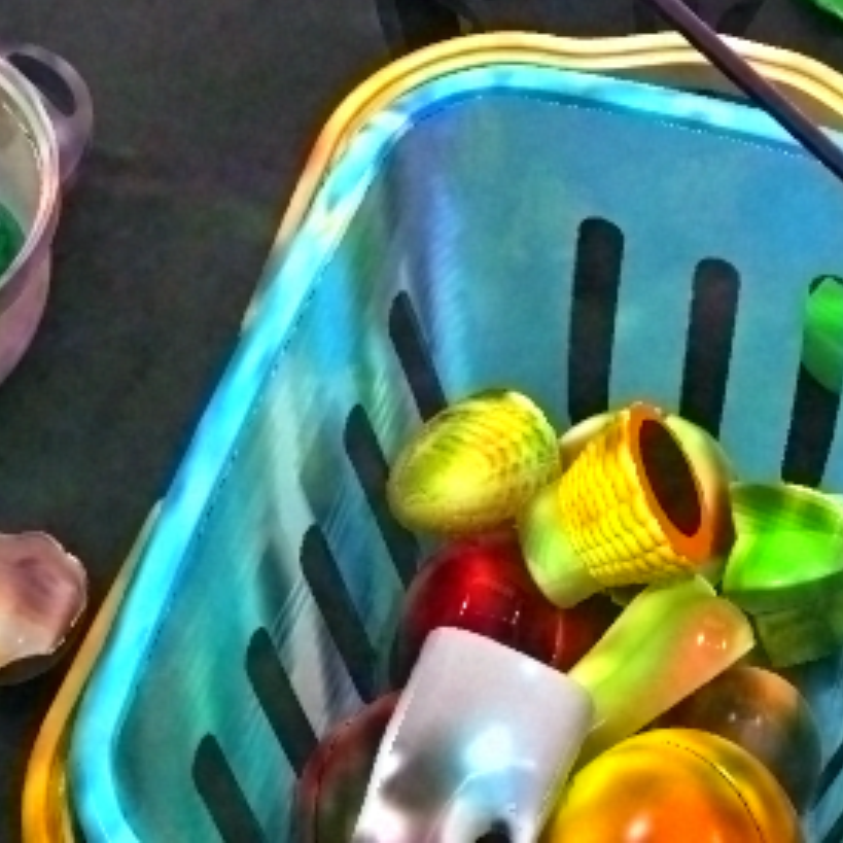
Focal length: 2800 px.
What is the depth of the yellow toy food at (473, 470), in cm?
73.6
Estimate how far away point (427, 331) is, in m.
0.73
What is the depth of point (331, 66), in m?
0.87
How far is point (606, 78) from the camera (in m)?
0.70
